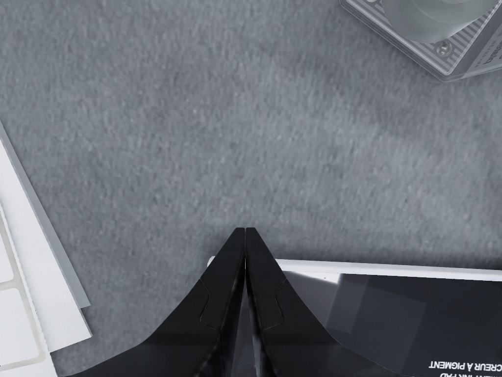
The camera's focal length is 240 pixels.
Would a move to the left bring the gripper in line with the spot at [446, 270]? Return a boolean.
False

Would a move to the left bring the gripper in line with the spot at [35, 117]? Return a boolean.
True

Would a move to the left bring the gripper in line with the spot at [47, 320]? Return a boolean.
True

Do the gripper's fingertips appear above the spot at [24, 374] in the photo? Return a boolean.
True

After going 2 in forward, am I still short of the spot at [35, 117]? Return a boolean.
True

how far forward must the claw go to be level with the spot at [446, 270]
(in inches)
0.5 in

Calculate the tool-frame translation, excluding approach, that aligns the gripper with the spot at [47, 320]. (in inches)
4.9 in to the left, 2.9 in down

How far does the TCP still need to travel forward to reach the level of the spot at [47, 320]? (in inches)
0.3 in

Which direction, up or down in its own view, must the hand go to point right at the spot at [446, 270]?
Down

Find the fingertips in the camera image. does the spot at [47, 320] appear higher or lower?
Lower

